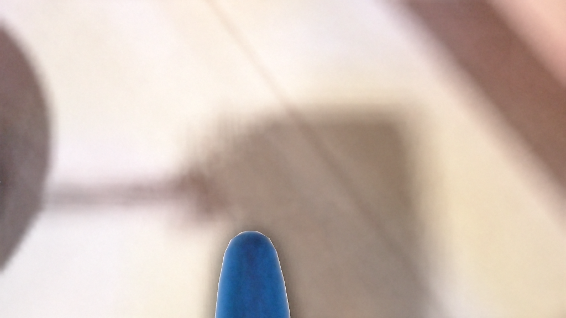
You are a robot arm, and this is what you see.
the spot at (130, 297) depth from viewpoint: 13.3 cm
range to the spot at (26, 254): 13.2 cm
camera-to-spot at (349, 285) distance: 14.4 cm
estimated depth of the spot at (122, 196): 14.2 cm
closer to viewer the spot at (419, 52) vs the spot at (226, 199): the spot at (226, 199)
